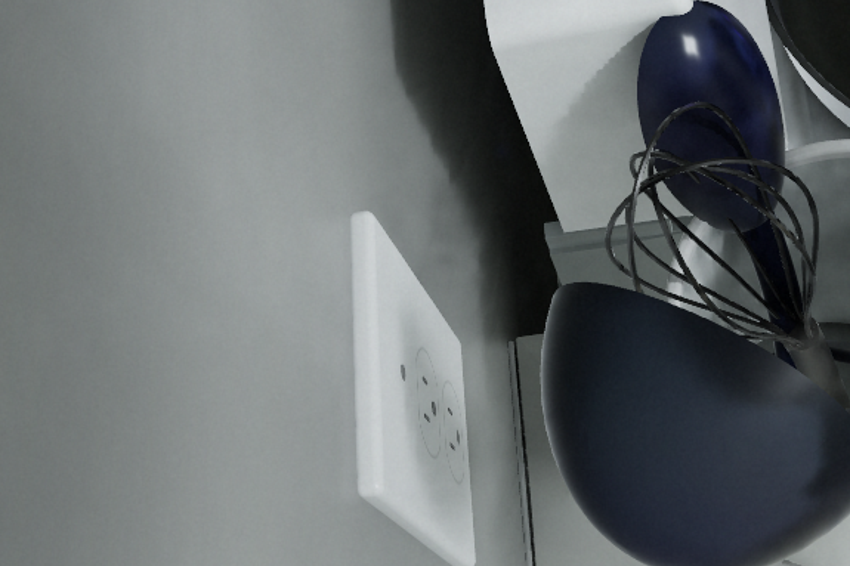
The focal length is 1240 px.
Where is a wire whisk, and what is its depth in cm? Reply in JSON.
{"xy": [810, 364], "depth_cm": 46.7}
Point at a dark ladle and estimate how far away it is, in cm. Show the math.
Location: (705, 418)
Endpoints: (541, 371), (838, 525)
Size in pixels = √((838 - 541)² + (525 - 371)²) = 335 px
Physical size ≈ 7.3 cm
Depth = focal length × physical size / size in pixels = 1240 × 7.3 / 335 = 27.0 cm
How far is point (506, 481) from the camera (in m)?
0.56
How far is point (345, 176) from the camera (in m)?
0.37
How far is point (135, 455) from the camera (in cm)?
21.4
